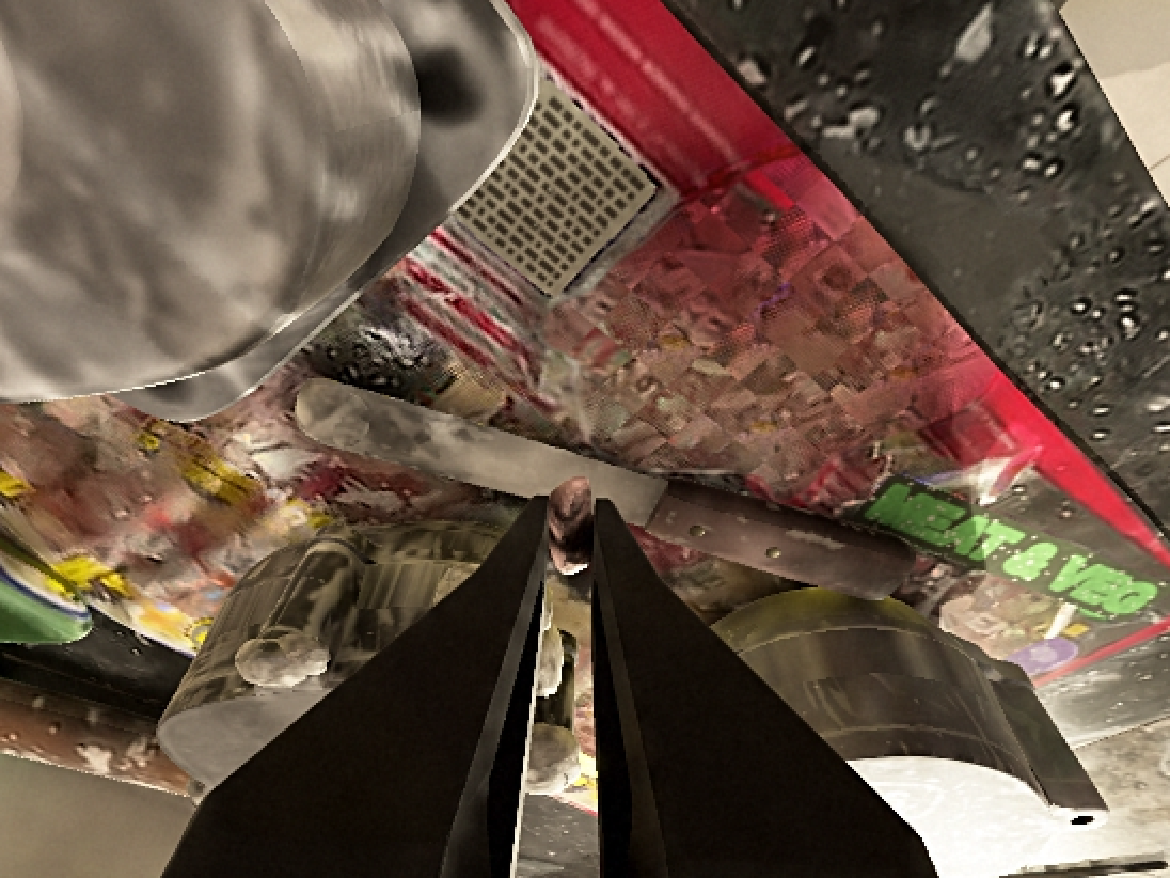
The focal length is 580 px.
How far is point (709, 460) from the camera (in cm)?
18.5
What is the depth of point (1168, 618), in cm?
21.5
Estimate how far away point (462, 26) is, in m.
0.084
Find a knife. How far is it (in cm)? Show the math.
Position in the image: (325, 419)
Edge pixels: (294, 406), (909, 574)
Apparent size = sqrt((909 - 294)**2 + (574 - 406)**2) = 638 px
True size ~ 19.8 cm
Distance = focal length * true size / apparent size = 580 * 19.8 / 638 = 18.0 cm
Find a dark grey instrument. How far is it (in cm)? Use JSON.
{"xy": [1115, 868], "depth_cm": 32.4}
